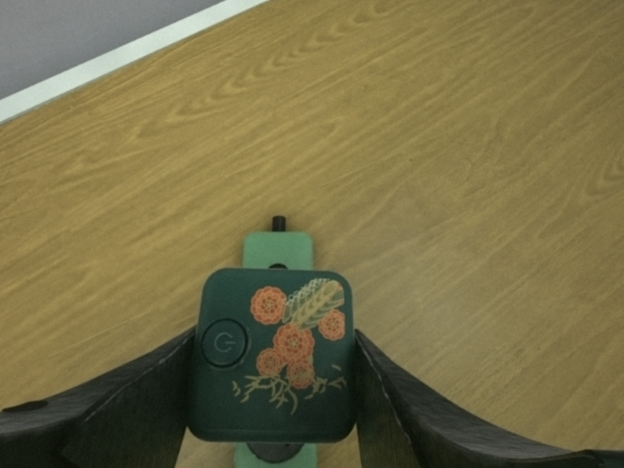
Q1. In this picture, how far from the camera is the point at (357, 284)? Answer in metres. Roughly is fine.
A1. About 0.25 m.

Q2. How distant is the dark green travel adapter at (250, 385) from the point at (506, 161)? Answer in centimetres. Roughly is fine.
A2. It's about 27 cm.

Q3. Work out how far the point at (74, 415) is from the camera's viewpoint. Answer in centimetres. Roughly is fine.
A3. It's roughly 6 cm from the lens.

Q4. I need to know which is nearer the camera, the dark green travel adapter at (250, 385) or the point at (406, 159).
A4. That's the dark green travel adapter at (250, 385).

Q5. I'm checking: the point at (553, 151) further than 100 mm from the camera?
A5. yes

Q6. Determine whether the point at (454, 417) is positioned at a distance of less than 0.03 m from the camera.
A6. no

